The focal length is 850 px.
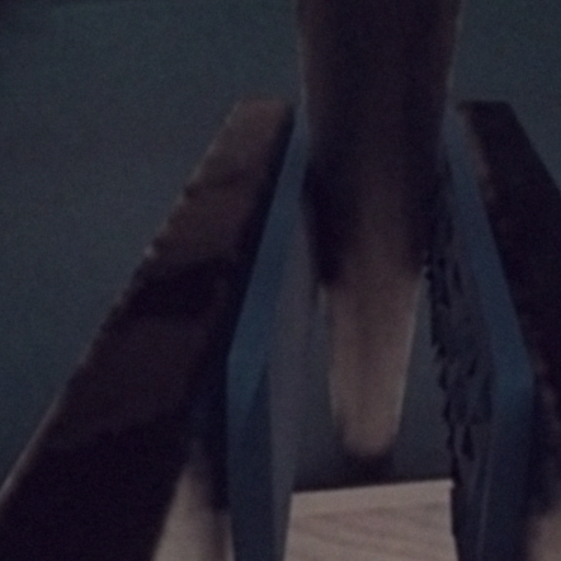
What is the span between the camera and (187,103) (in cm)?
22.4

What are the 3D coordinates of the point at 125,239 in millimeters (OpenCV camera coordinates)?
(-37, -10, 208)

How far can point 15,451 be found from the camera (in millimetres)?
189

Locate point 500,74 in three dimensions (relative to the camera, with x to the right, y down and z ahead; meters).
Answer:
(0.059, -0.056, 0.222)

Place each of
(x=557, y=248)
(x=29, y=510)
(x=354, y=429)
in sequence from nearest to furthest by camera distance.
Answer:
1. (x=29, y=510)
2. (x=557, y=248)
3. (x=354, y=429)

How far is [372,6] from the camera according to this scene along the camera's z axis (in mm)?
50

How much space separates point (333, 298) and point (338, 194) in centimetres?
2.3

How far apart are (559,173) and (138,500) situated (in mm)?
192

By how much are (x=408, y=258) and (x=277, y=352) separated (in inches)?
1.33

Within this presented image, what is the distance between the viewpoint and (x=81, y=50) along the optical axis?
0.233 meters

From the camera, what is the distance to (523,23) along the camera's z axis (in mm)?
229

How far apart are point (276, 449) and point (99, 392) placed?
13 mm

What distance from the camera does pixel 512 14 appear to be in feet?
0.756

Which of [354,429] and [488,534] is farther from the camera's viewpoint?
[354,429]

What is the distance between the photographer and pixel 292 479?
0.214 feet

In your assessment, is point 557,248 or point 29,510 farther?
point 557,248

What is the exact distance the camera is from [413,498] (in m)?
0.170

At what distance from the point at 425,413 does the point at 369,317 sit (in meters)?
0.099

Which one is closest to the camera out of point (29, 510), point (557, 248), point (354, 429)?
point (29, 510)

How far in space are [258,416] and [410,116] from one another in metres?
0.026

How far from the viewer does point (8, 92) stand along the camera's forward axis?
0.748 ft

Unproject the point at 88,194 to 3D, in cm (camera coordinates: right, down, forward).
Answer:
(-4.7, -2.1, 21.4)

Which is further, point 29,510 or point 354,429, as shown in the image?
point 354,429
